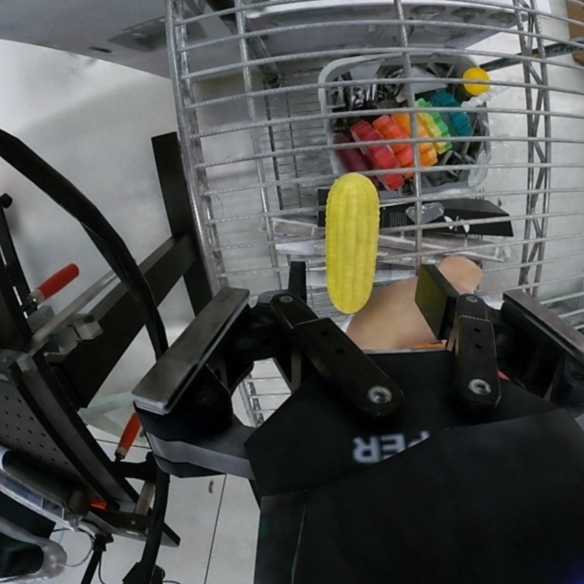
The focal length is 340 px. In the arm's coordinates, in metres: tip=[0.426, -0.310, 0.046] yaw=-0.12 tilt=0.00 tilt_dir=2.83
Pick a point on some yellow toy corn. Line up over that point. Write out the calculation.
Yellow toy corn: at (356, 221)
Where the gripper would land: (353, 256)
Offset right in the image ≈ 0.000 m
Offset up in the image ≈ 0.021 m
Image right, in the arm's axes = (cos(yaw), sin(yaw)) = (cos(-0.12), sin(-0.12)) = (0.993, -0.120)
Image up, in the arm's axes = (-sin(yaw), cos(yaw)) = (0.120, 0.993)
Move = offset right × image right + offset up × image up = 0.000 × (0.993, -0.120) + 0.021 × (0.120, 0.993) = (0.003, 0.021) m
Goal = tip + move = (0.426, -0.310) + (0.003, 0.021) = (0.429, -0.289) m
Distance to move = √(0.003² + 0.021²) = 0.021 m
Lined up before the move (within 0.02 m)? 0.021 ≥ 0.02, so no
